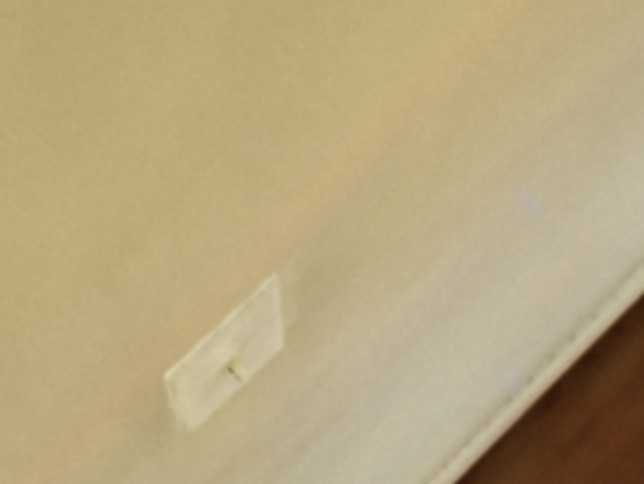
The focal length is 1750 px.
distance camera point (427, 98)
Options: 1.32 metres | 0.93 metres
0.93 metres
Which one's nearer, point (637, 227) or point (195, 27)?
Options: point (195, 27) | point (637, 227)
point (195, 27)
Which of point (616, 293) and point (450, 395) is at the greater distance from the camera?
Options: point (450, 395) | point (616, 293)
point (616, 293)
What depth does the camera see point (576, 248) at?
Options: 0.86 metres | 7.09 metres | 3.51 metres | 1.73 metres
1.73 metres
